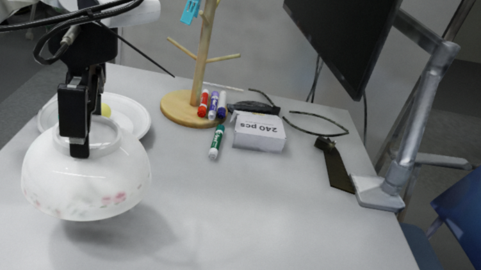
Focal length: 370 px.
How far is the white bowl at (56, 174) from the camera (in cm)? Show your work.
Physical span ≈ 16.3 cm
Edges: (21, 183), (147, 156)
Span in the image = √((147 − 21)² + (183 − 156)²) = 129 px
Depth = focal length × physical span / span in the image = 370 × 16.3 / 129 = 46.8 cm
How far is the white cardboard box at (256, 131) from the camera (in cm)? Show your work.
Physical span ≈ 11.4 cm
Edges: (234, 129), (285, 135)
Span in the image = √((285 − 234)² + (135 − 129)²) = 51 px
Depth = focal length × physical span / span in the image = 370 × 11.4 / 51 = 82.7 cm
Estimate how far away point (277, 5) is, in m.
1.43
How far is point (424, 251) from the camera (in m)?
1.07
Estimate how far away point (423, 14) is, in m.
1.40
